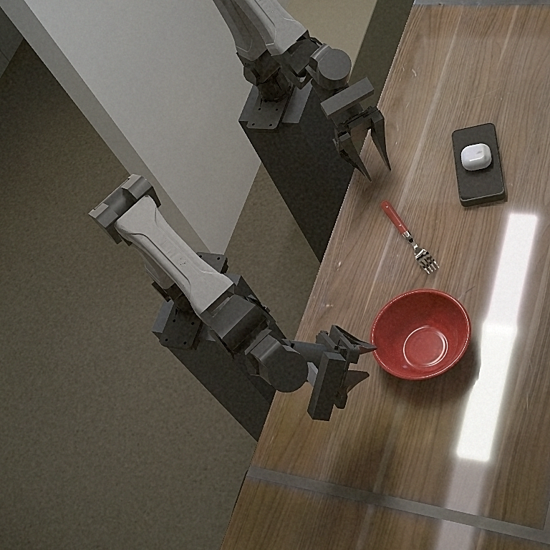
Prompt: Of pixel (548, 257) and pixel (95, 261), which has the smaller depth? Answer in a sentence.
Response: That's pixel (548, 257).

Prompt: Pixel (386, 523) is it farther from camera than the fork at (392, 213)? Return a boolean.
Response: false

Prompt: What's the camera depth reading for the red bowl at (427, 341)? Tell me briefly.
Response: Close to 1.55 metres.

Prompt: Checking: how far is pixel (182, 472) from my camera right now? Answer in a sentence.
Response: That's 2.59 metres.

